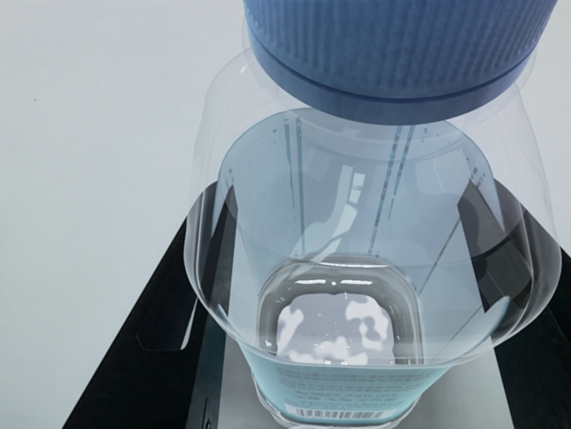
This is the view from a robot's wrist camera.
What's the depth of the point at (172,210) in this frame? 242 mm.
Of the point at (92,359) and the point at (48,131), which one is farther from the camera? The point at (48,131).
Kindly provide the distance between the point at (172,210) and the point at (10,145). 104 mm.
